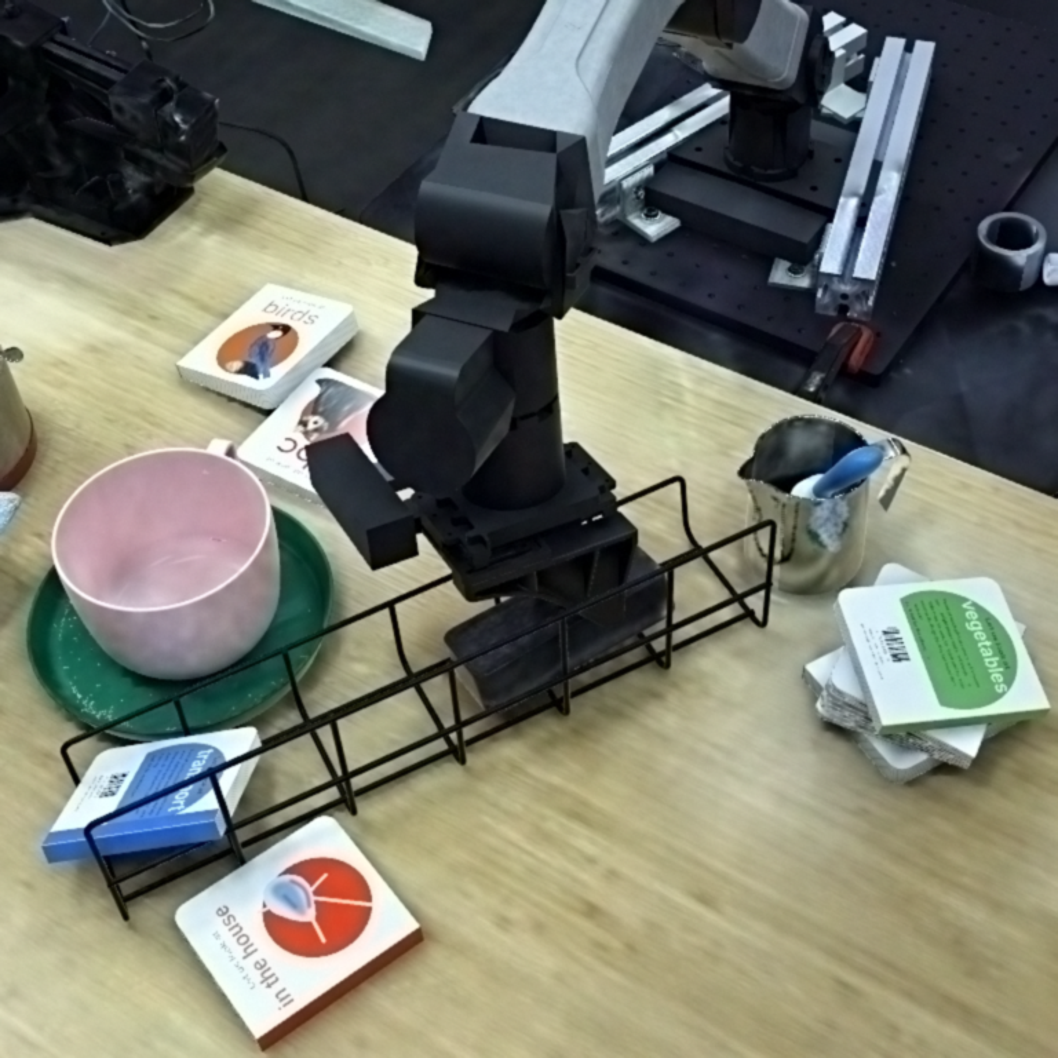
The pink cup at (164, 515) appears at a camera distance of 105.0 centimetres.
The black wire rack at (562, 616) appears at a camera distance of 89.2 centimetres.
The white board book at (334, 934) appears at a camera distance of 88.4 centimetres.
